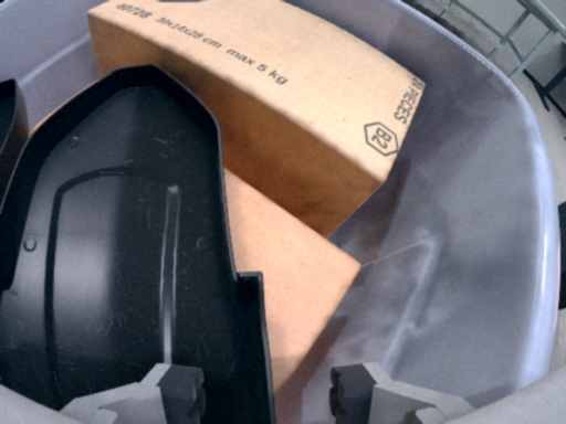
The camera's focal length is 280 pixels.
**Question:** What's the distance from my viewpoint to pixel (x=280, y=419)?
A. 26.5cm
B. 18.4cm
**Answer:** B

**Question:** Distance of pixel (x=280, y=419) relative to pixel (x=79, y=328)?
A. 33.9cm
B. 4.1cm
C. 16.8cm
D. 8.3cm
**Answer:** C

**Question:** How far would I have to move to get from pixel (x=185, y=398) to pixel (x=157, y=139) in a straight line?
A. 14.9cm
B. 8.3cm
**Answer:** A

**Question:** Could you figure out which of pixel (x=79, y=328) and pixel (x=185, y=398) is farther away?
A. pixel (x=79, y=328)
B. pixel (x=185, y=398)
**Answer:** A

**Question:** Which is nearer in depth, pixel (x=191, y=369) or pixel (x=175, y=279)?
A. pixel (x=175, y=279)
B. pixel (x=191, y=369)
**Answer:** B

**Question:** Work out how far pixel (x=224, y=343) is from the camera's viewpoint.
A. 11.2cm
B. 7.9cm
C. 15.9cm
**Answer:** A

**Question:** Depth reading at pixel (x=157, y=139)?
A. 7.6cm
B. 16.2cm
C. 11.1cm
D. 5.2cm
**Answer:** B

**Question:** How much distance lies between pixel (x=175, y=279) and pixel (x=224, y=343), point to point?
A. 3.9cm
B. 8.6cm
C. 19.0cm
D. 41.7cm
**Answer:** A

